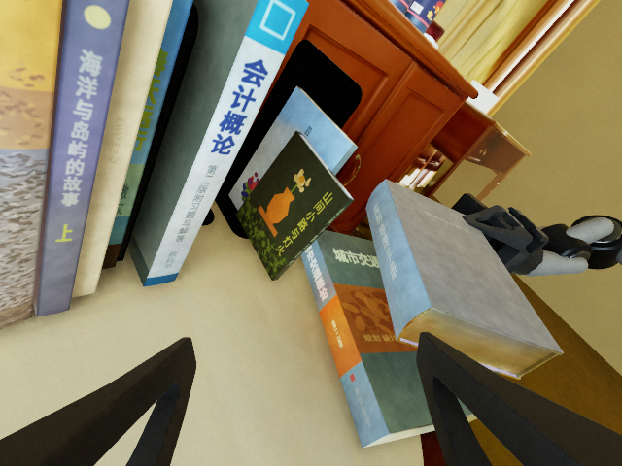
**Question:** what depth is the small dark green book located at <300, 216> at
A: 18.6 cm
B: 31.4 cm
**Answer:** B

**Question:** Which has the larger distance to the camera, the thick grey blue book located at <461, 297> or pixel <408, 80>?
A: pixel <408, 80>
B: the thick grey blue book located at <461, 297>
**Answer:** A

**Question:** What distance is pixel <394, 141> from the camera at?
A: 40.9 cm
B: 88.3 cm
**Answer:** B

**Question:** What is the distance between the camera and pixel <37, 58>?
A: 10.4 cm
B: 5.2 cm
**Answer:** A

